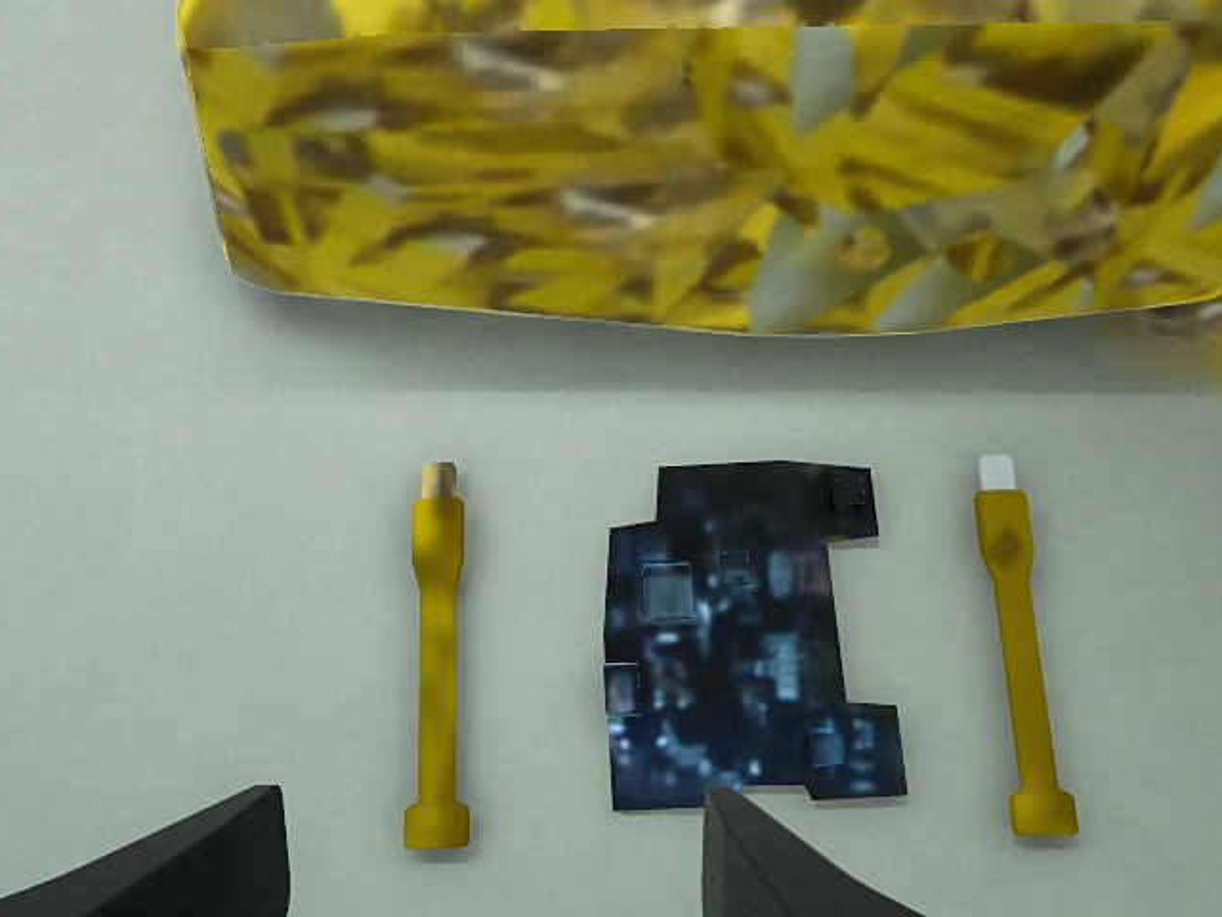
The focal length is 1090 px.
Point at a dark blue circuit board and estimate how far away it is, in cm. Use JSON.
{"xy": [749, 665], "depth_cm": 19.1}
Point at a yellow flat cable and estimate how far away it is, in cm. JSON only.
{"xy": [1016, 625], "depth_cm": 19.3}
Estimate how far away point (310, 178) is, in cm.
17.7
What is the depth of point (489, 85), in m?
0.162
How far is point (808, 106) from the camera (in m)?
0.165
